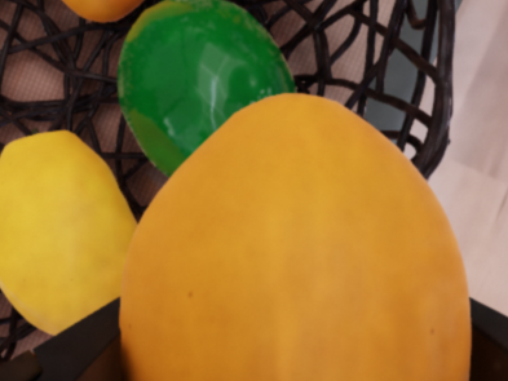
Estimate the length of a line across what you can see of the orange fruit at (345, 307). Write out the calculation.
Actual size ≈ 5.0 cm
Edges: (120, 307), (470, 307)
Apparent size = 470 − 120 = 350 px
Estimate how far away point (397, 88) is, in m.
0.264
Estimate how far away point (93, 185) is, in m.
0.207
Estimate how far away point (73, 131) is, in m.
0.268
